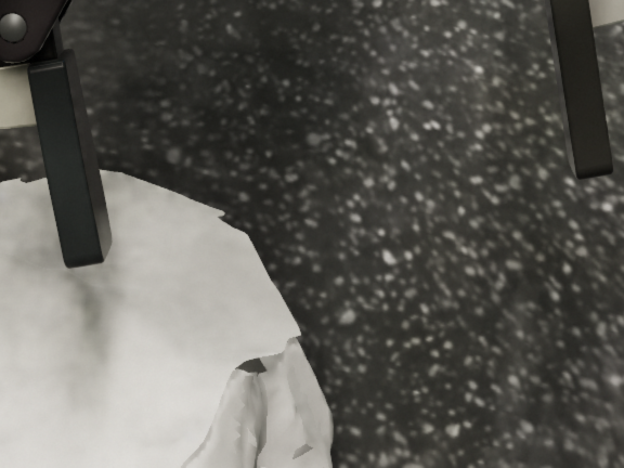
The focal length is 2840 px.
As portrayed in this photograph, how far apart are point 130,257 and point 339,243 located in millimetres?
61

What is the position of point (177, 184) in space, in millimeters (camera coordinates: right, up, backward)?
(-30, 11, -626)

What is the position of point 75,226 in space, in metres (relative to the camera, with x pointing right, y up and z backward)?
(-0.042, 0.001, -0.500)

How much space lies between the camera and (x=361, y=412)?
0.604m

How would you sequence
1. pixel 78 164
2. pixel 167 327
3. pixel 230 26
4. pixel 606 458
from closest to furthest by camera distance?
pixel 78 164, pixel 167 327, pixel 606 458, pixel 230 26

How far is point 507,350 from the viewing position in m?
0.623

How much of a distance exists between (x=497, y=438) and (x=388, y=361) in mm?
29

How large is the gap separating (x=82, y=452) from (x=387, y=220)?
0.423 feet

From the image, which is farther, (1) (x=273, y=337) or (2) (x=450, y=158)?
(2) (x=450, y=158)

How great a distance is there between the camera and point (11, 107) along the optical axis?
1.638ft

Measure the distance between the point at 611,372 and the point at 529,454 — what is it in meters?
0.031

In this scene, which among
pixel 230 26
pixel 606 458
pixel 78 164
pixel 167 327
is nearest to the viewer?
pixel 78 164

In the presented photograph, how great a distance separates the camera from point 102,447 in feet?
1.740

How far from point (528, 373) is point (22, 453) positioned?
13.7cm

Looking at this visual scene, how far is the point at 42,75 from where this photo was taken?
1.624 feet

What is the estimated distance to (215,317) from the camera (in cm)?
57.6

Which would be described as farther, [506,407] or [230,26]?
[230,26]

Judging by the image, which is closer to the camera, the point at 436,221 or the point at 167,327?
the point at 167,327

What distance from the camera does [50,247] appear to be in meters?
0.581

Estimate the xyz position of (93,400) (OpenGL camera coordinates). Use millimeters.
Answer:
(-41, -32, -539)

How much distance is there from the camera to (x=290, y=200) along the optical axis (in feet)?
2.070

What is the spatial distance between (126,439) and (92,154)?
57mm

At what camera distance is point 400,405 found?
0.608 meters
